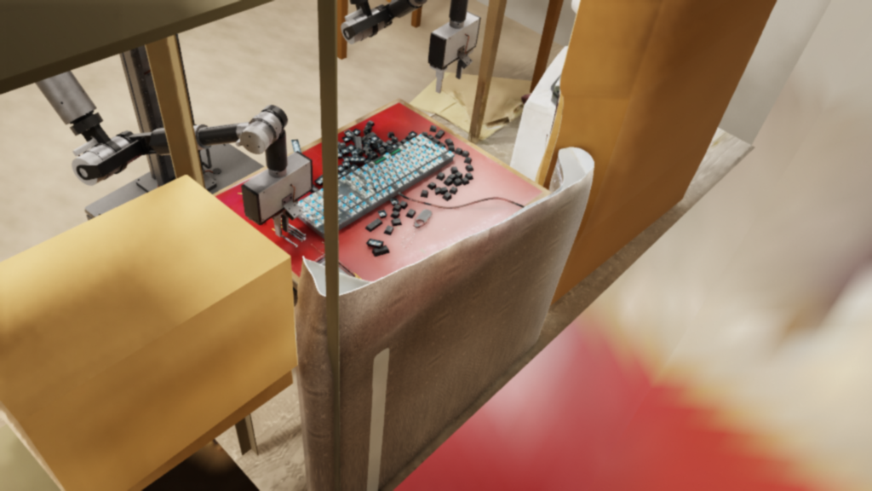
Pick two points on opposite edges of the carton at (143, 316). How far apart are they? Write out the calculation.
Real span ≈ 40.3 cm
Edges: (4, 420), (259, 232)
Apparent span = √((259 − 4)² + (420 − 232)²) = 317 px
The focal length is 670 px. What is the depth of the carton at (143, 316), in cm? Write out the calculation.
Depth = focal length × real span ÷ apparent span = 670 × 40.3 ÷ 317 = 85.2 cm
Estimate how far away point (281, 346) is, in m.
1.13
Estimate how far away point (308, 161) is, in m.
1.39
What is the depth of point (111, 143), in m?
1.33
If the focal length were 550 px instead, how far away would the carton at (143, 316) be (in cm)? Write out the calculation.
Depth = focal length × real span ÷ apparent span = 550 × 40.3 ÷ 317 = 69.9 cm
